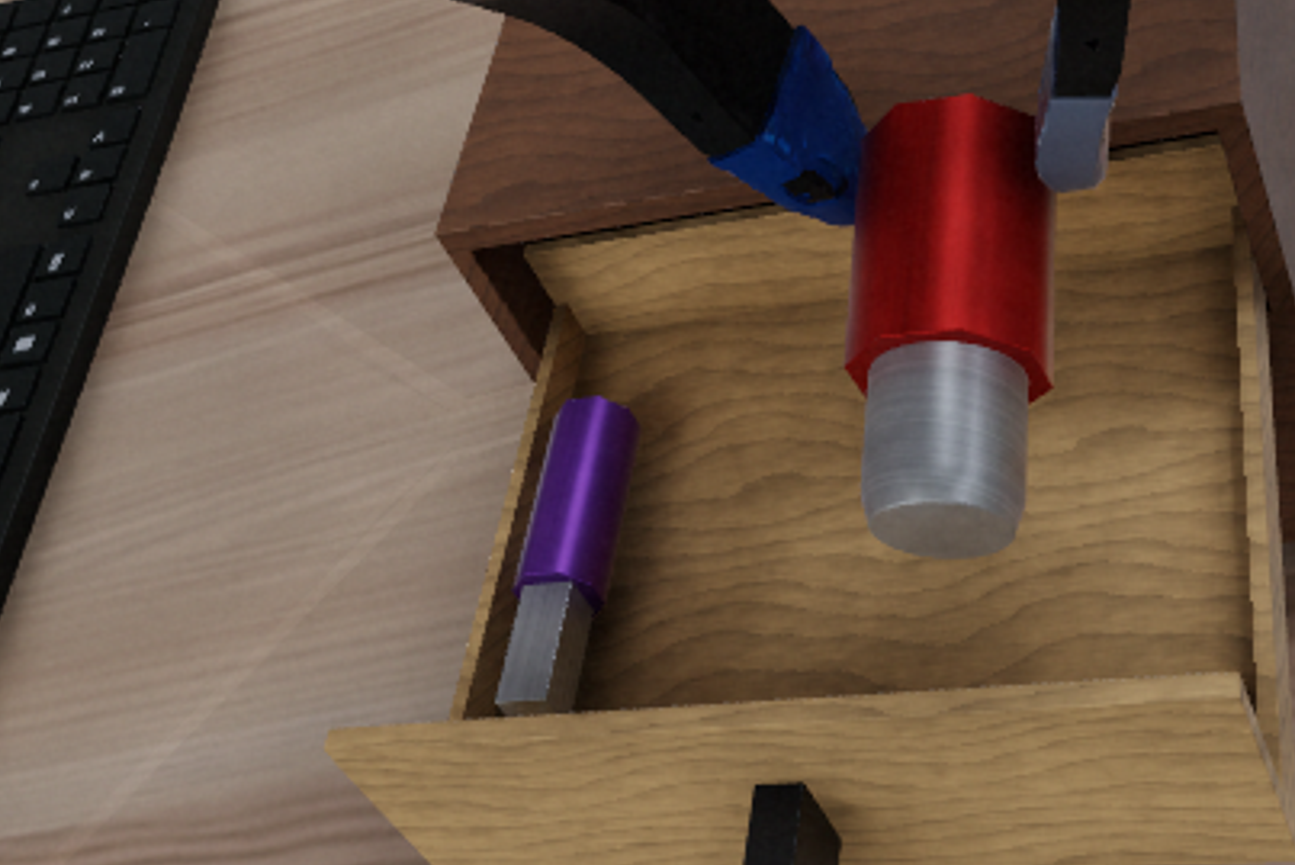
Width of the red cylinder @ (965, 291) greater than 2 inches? no
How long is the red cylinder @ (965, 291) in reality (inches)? It comes to about 2.7 inches.
